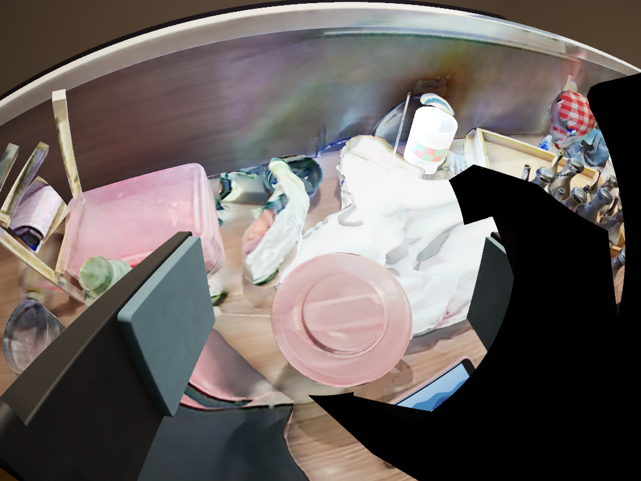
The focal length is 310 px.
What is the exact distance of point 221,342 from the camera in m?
0.356

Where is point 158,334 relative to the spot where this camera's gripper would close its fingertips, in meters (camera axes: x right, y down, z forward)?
(-0.039, 0.007, -0.031)

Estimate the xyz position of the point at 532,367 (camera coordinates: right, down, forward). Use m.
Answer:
(0.012, 0.007, 0.014)

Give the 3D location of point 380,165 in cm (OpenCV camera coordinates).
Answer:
(10.0, -12.5, 50.7)

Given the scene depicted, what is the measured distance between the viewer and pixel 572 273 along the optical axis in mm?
14

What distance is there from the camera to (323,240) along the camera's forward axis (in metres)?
0.425

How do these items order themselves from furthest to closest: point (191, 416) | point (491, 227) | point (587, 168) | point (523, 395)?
point (587, 168) → point (491, 227) → point (191, 416) → point (523, 395)

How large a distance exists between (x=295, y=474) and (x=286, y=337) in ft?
0.612

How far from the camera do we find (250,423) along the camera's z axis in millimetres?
295

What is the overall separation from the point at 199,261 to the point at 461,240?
1.399ft

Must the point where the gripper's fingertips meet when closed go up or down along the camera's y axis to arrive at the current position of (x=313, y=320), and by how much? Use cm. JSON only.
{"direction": "down", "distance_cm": 5.1}

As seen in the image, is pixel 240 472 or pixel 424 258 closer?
pixel 240 472

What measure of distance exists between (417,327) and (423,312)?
0.019 m

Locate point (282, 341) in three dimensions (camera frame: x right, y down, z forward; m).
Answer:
(-0.030, 0.079, 0.236)

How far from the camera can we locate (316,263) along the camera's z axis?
0.890 ft

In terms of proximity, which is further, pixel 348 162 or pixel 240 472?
pixel 348 162

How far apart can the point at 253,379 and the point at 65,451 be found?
33.6cm

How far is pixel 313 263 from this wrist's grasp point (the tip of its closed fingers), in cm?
18.6

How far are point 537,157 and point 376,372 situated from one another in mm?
665

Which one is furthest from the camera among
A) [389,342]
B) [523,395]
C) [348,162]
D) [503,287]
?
[348,162]

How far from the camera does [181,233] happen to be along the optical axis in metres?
0.079

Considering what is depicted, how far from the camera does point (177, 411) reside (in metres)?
0.285

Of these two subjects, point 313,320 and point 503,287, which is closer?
point 503,287

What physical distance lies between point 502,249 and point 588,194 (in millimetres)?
722

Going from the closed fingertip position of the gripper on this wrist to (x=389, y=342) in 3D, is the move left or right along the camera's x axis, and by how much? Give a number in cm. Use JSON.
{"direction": "right", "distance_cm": 4.8}

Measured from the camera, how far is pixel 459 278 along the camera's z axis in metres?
0.390

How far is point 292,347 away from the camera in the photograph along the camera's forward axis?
0.232 metres
